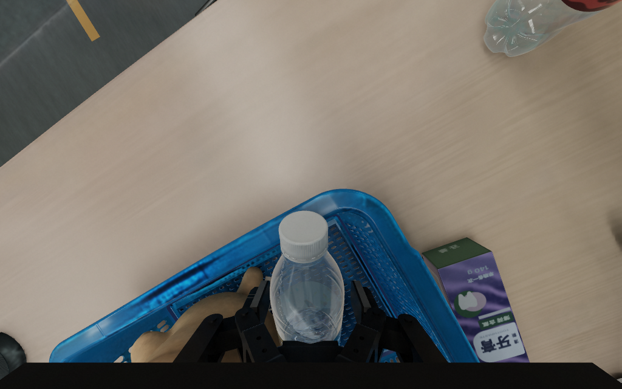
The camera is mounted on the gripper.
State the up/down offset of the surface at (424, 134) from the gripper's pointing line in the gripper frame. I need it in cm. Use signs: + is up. +14.1
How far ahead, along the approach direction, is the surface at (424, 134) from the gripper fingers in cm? 7.2
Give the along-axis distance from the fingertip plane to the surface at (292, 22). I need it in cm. 8.2
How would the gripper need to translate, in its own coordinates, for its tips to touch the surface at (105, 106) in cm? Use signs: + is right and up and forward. -25.3, +17.9, +10.3
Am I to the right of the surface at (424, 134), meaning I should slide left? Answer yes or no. No.
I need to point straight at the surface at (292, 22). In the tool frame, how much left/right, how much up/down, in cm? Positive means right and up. -2.0, +26.1
